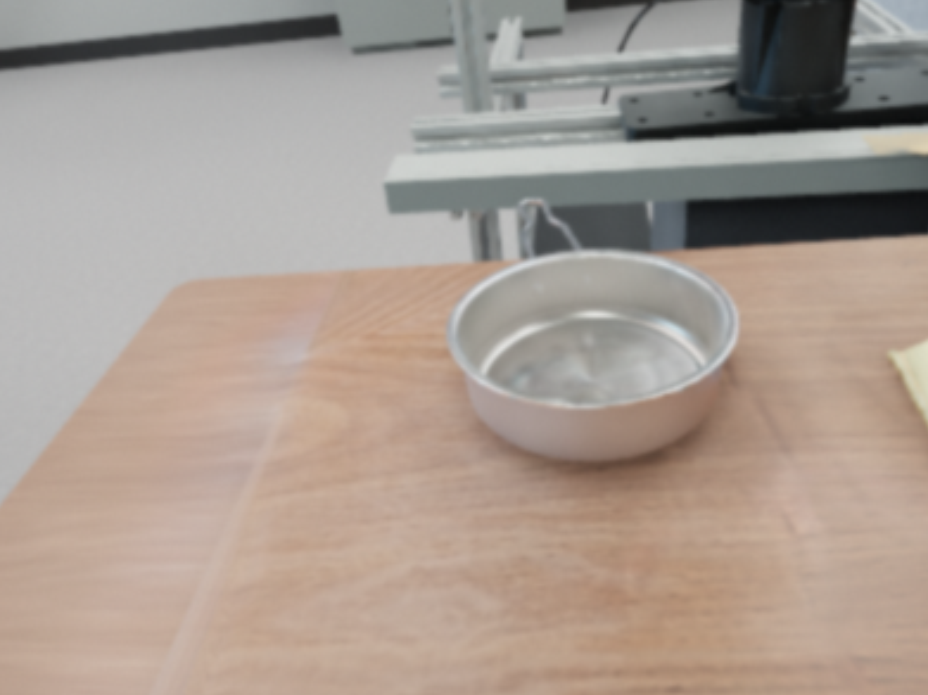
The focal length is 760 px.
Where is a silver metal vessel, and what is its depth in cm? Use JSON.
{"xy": [573, 385], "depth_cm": 27.6}
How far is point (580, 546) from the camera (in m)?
0.217
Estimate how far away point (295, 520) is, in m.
0.237
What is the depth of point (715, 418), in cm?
25.4
